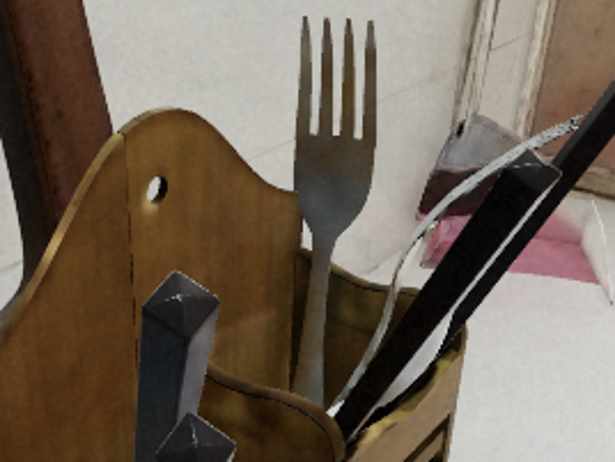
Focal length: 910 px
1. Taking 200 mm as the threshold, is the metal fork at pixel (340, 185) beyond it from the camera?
Yes.
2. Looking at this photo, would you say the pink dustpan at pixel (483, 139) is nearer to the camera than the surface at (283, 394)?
No.
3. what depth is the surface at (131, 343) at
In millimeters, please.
Around 247 mm.
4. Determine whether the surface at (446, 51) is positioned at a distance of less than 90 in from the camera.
Yes.
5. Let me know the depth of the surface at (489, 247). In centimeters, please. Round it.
Around 16 cm.
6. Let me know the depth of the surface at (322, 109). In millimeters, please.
Around 287 mm.
